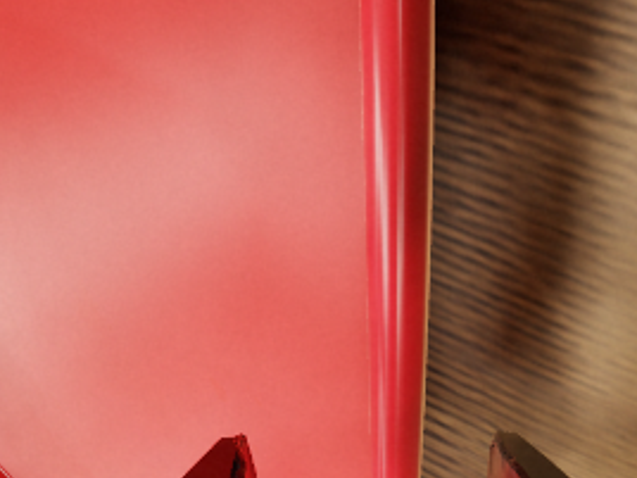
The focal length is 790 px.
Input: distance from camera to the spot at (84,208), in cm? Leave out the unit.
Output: 16.5
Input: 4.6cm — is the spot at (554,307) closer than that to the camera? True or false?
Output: False
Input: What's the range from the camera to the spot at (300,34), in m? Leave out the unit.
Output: 0.100
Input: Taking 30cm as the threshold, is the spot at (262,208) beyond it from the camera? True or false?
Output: False
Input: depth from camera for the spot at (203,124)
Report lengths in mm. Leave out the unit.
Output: 123
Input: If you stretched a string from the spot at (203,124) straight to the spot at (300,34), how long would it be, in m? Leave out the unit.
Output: 0.029
